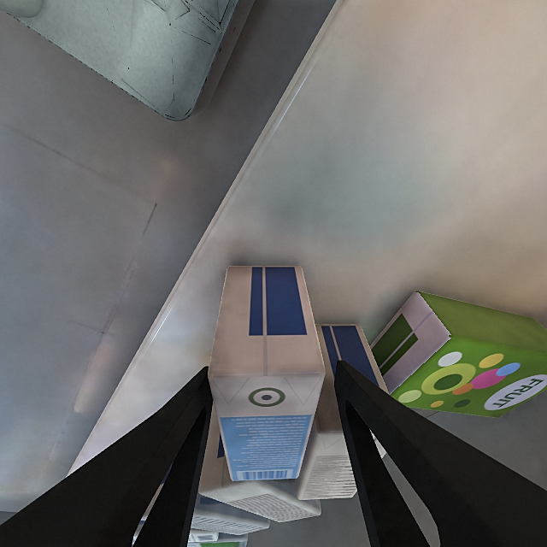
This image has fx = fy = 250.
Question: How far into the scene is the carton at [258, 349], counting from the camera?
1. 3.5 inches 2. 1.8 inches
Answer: 1.

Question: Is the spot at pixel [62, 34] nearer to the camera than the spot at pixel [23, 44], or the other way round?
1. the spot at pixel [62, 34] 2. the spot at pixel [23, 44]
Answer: 1.

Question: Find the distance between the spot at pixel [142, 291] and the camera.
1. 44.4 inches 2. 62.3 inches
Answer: 1.

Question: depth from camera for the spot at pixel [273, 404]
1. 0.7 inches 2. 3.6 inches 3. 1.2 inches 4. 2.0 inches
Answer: 2.

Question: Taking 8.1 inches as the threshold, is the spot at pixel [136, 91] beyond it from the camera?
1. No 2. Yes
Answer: 2.

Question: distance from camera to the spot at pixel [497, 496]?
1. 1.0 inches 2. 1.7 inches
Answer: 2.

